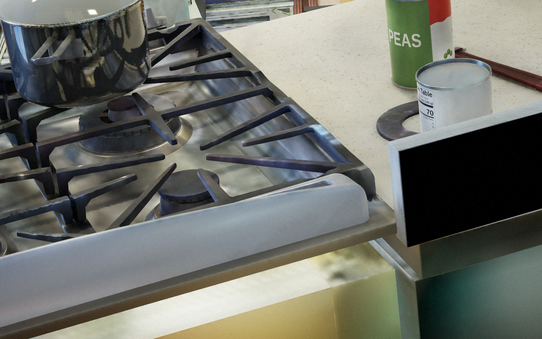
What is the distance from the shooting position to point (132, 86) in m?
1.91

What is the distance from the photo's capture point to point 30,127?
1886 mm

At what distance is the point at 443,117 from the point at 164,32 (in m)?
0.53

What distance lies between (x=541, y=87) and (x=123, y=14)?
1.540 ft

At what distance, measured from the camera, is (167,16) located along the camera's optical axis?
2.43 m

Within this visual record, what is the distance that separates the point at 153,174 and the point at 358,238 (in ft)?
1.16

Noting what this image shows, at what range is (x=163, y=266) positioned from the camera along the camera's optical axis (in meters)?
1.57

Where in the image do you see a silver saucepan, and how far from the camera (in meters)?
(36, 56), 1.735 meters

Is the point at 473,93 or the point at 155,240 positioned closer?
the point at 155,240

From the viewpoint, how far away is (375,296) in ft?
5.41

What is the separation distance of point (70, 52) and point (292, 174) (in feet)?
0.90

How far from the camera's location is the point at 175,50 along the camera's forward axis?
210.3cm

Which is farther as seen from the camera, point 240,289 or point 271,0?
point 271,0

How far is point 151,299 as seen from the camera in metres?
1.56

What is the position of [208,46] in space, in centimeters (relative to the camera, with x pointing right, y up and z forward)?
(-7.6, 15.1, 209.4)

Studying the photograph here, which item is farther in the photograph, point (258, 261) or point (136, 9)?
point (136, 9)

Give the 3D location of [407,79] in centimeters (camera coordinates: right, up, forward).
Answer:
(15.5, 10.2, 193.9)

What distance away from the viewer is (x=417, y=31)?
1.91 meters
